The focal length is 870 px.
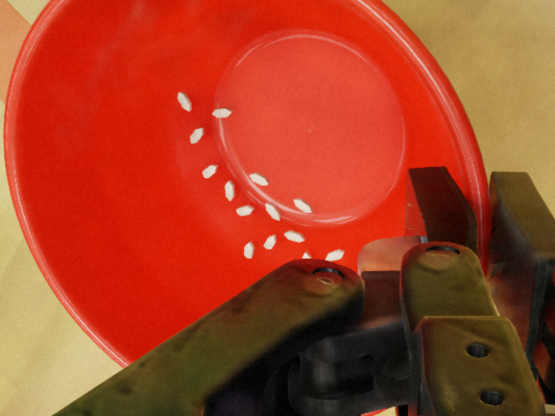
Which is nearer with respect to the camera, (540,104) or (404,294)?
(404,294)

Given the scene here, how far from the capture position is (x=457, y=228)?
14.4 centimetres

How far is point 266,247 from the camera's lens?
0.757 ft

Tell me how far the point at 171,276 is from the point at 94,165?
0.034 m

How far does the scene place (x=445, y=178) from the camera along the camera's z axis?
0.164 meters

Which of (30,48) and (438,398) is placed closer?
(438,398)

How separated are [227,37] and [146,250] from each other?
0.058 metres

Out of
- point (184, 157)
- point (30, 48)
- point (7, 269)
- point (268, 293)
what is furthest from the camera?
point (7, 269)

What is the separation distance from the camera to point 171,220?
0.227m

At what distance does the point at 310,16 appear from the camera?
0.204 meters

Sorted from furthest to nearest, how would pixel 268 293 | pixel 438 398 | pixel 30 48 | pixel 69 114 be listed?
pixel 69 114
pixel 30 48
pixel 268 293
pixel 438 398

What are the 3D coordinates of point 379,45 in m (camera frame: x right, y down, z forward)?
(0.023, -0.037, 0.198)

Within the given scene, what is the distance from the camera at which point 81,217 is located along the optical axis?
21.1 centimetres

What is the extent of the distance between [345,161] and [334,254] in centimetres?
2.4

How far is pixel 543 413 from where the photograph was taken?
9.2 centimetres

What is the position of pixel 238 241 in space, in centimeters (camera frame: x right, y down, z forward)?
(-1.0, 0.9, 23.2)

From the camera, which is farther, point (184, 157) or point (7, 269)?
point (7, 269)

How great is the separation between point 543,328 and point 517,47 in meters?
0.110

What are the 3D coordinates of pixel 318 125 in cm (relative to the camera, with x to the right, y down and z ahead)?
(1.0, -2.1, 22.0)

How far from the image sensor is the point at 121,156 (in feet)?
0.715

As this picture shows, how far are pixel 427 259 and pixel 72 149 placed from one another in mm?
108

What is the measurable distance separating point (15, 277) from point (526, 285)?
250mm

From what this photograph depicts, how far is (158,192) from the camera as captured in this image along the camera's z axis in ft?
0.741
